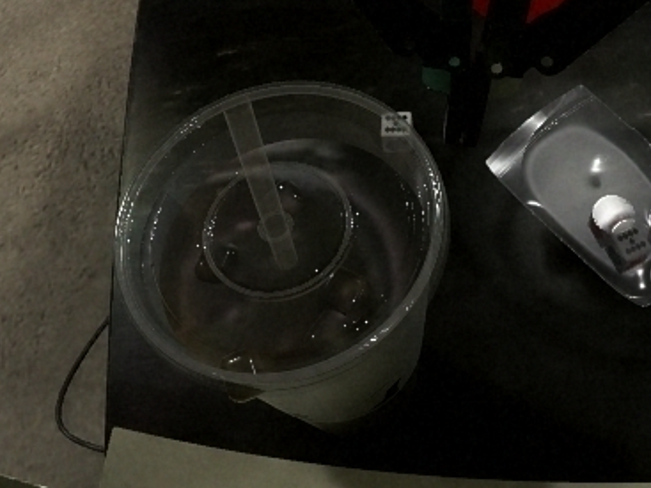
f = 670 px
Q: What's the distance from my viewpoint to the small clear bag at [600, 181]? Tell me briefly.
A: Around 12.3 inches.
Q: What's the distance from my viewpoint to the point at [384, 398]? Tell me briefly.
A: Around 9.1 inches.
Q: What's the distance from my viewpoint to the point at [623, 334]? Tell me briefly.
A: Around 11.6 inches.
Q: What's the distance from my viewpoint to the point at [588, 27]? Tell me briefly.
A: Around 8.8 inches.
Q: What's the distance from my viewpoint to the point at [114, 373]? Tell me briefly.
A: Around 13.1 inches.
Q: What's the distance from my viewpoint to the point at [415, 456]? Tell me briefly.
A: Around 11.4 inches.
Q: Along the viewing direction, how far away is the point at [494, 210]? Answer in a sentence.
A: Its depth is about 13.2 inches.
